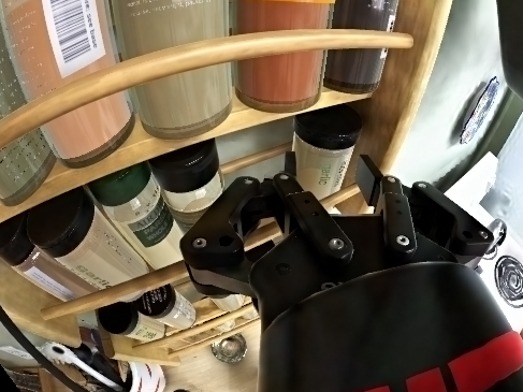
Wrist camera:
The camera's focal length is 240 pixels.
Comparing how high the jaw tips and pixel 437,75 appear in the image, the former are lower.
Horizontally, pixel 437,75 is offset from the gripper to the right.
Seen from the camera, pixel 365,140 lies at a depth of 182 mm.
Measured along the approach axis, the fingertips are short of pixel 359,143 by 19 mm.
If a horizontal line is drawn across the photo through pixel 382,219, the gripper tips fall above it.
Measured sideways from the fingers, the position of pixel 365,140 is 33 mm right.
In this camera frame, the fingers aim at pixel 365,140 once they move up.
